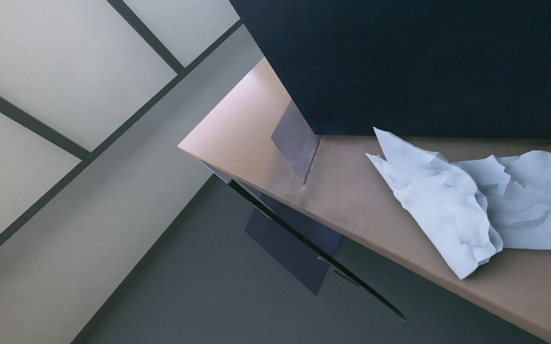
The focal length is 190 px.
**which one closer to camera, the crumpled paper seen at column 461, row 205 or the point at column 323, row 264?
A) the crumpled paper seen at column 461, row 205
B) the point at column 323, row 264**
A

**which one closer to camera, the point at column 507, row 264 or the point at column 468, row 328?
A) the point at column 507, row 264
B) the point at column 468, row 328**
A

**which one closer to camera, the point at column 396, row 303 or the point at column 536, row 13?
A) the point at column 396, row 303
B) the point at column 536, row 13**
B

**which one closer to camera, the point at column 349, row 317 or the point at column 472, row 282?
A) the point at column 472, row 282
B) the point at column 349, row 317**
A

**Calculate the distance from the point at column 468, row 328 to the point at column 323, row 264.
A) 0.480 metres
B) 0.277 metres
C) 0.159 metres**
A

